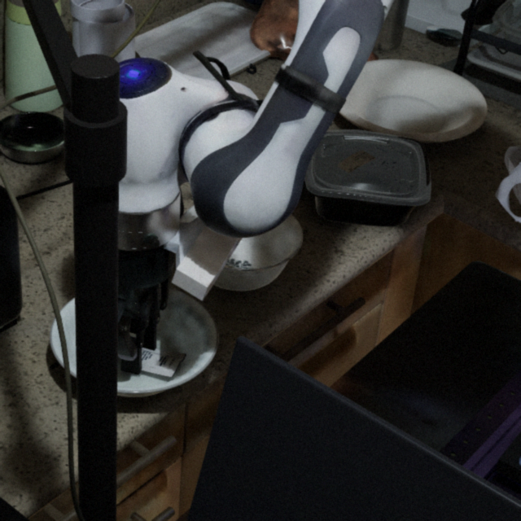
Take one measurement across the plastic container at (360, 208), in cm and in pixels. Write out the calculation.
True size ≈ 12.0 cm
Opposite edges: (315, 205), (407, 218)
Size in the image = sqrt((407 - 315)^2 + (218 - 205)^2) = 93 px
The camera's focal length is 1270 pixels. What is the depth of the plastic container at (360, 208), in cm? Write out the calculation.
Depth = focal length * true size / size in the image = 1270 * 12.0 / 93 = 163.9 cm
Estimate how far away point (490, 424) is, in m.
1.37
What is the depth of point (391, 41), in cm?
202.4
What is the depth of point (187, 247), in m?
1.26
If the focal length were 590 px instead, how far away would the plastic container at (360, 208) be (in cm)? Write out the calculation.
Depth = focal length * true size / size in the image = 590 * 12.0 / 93 = 76.1 cm
